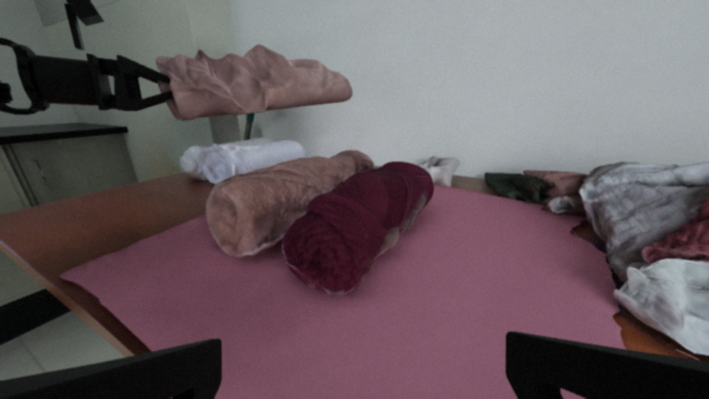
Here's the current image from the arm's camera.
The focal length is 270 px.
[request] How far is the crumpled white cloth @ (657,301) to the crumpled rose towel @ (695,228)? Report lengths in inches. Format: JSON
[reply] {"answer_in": 4.7}
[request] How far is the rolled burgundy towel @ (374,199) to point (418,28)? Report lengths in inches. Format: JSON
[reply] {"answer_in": 25.1}
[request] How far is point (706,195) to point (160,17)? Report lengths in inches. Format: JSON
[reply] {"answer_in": 59.2}
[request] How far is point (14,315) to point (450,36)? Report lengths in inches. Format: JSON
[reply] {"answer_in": 83.6}
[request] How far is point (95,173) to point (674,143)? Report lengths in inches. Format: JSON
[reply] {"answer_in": 84.3}
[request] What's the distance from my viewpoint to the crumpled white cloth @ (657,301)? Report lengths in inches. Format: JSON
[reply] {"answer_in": 10.5}
